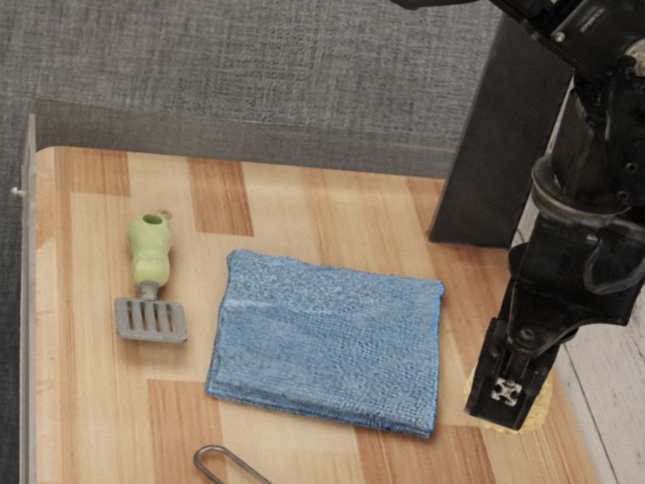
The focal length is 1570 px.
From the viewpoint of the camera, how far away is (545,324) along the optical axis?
57.4 cm

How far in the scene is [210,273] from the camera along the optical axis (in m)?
0.765

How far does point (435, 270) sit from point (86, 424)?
0.720 feet

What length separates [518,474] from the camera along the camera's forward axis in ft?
2.292

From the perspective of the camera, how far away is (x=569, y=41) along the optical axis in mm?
519

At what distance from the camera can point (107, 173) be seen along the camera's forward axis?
0.812m

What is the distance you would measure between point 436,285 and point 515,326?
0.703 feet

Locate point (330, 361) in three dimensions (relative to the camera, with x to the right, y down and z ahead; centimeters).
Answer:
(0.4, 5.5, 71.9)

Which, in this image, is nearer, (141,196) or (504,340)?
(504,340)

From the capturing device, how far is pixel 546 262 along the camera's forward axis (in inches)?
22.89

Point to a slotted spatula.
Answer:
(148, 269)

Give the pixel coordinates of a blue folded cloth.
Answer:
(317, 334)

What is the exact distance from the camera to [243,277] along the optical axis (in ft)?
2.481

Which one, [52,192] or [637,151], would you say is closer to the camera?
[637,151]

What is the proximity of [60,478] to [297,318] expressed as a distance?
0.150 metres

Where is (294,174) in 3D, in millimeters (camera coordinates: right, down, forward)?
(-15, -37, 848)

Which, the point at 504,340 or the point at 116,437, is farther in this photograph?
the point at 116,437

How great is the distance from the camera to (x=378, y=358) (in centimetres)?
72.9

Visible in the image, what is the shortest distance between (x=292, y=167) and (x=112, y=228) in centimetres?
12.0
